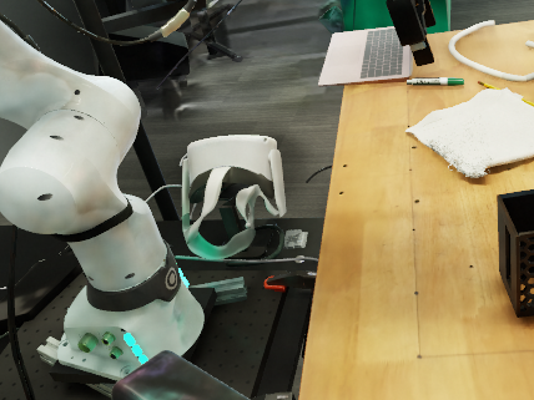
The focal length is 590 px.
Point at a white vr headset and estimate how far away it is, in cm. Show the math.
Position in the image: (231, 161)
Edges: (233, 135), (233, 255)
Size in the image = 255 - 135 = 120 px
True size ≈ 20.8 cm
Depth = focal length × true size / size in the image = 590 × 20.8 / 120 = 102.3 cm
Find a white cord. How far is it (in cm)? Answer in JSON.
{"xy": [456, 56], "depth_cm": 136.7}
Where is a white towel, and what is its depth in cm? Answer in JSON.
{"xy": [505, 119], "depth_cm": 110.3}
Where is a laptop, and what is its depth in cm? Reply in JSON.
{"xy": [387, 51], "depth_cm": 145.6}
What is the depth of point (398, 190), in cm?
100.3
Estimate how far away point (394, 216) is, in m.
0.947
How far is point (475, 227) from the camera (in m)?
0.890
